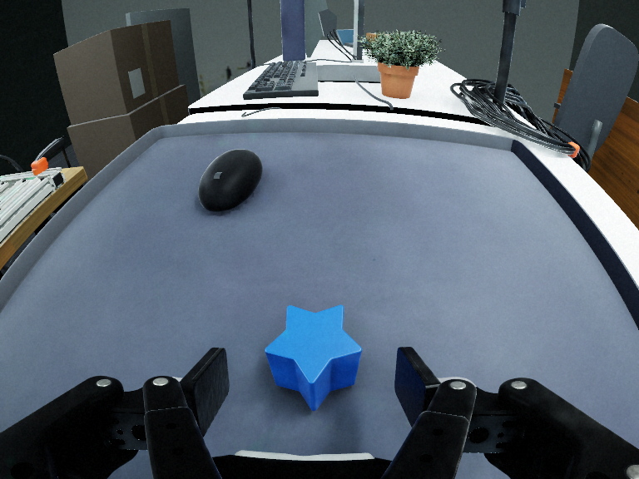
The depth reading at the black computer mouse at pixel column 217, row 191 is 11 inches.
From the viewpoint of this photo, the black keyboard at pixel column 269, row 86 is 22 inches away.
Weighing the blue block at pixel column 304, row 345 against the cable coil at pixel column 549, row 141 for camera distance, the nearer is the blue block.
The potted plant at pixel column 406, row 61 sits 20 inches from the camera.
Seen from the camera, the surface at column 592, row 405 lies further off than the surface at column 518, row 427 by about 2 inches.
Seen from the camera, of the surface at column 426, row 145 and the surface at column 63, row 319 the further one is the surface at column 426, row 145.
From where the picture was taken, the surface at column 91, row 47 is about 40 inches away.
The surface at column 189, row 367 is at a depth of 6 inches.
